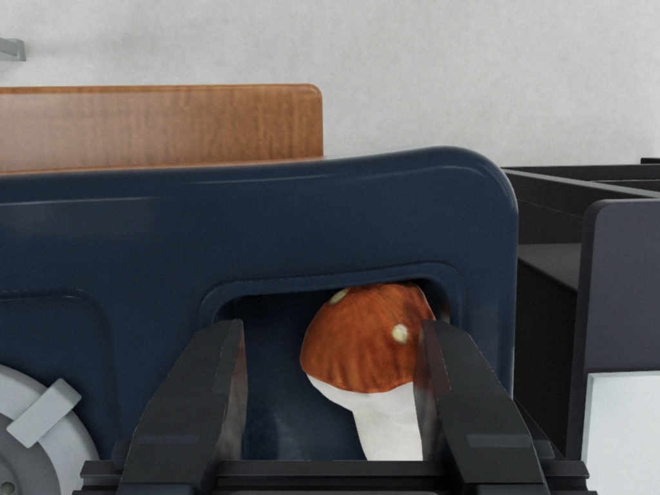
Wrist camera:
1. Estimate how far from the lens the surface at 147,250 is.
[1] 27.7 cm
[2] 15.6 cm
2
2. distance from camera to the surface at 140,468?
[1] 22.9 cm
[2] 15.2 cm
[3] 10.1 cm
3
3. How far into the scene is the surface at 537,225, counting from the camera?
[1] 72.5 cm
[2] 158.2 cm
1
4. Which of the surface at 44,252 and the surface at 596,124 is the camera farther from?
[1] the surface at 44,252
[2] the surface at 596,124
2
